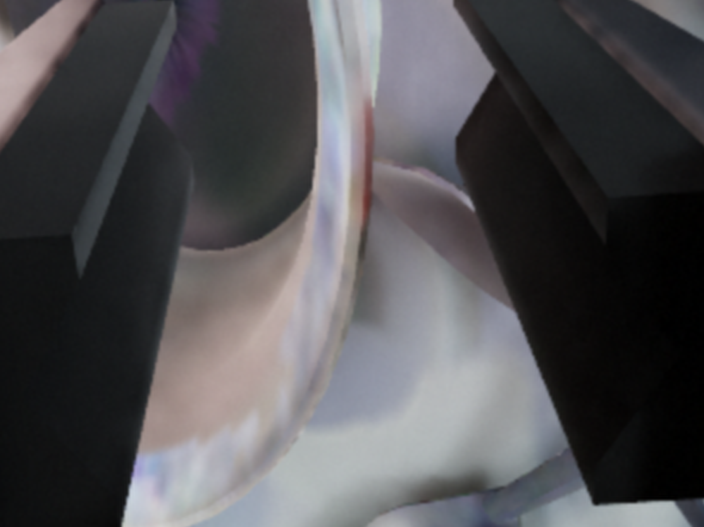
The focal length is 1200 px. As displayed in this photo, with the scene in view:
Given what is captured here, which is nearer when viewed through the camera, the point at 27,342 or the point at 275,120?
the point at 27,342

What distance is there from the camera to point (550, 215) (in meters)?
0.10

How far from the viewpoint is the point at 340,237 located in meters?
0.13

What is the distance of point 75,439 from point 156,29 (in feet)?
0.17

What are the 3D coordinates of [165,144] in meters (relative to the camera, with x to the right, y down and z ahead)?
(-0.020, -0.013, 0.127)

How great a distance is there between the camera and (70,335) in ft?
0.26

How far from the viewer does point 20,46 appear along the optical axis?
10.6cm

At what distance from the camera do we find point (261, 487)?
0.24 meters

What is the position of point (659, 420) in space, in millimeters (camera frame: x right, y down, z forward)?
(18, 9, 72)

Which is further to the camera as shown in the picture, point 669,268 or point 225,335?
point 225,335

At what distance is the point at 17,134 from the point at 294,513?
161mm

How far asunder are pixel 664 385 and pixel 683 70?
2.6cm

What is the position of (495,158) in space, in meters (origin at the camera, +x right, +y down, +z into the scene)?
(0.014, -0.010, 0.118)

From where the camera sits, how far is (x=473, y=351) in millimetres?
189

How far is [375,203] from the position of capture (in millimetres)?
192

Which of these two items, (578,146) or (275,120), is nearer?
(578,146)

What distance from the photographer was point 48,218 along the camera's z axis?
68mm

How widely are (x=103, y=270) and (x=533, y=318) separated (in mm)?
33

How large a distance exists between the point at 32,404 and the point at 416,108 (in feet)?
0.39

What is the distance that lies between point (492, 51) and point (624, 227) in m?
0.04

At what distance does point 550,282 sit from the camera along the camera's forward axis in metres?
0.09
